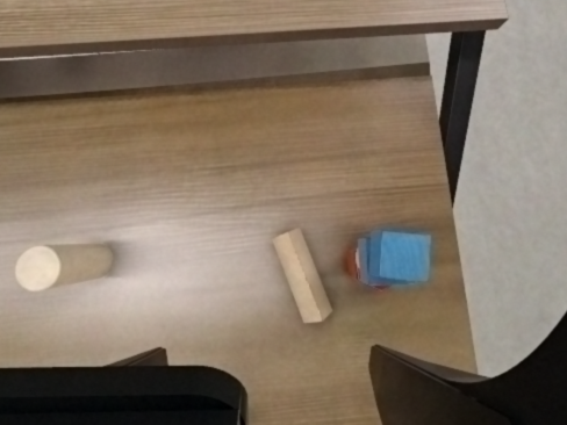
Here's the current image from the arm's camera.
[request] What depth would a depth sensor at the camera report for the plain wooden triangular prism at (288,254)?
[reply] Estimated at 14.1 in.
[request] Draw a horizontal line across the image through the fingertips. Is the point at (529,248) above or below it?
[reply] The point at (529,248) appears above the fingertips in the image.
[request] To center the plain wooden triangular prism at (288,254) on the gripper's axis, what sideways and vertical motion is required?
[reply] To center the plain wooden triangular prism at (288,254) on the tool axis, the gripper moves 0.4 in to the right and 3.8 in down.
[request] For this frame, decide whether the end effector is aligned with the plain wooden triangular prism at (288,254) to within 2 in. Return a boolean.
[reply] false
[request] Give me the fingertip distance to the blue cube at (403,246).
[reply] roughly 4.8 in
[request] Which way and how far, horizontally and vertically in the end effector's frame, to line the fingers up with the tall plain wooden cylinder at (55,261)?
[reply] In the end effector's frame, pointing the fingers straight at the tall plain wooden cylinder at (55,261) calls for a shift of 5.6 in to the left and 1.9 in down.
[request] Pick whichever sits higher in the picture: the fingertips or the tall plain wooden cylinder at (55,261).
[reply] In the picture, the tall plain wooden cylinder at (55,261) appears higher than the fingertips.
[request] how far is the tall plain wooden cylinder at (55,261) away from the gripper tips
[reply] Roughly 7.5 in.
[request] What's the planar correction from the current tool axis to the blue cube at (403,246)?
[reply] Shift 3.0 in to the right and 1.0 in down.
